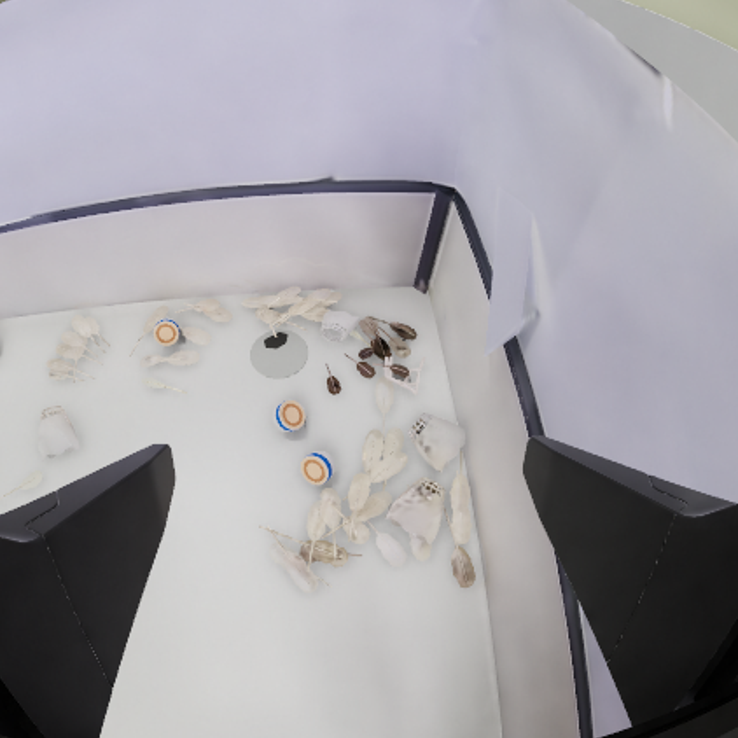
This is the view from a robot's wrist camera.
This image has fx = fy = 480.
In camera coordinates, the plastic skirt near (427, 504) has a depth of 371 mm.
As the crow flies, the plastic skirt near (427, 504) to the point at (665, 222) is 283 mm.
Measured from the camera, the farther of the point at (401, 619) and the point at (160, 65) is the point at (401, 619).
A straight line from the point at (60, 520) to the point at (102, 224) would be 415 mm long.
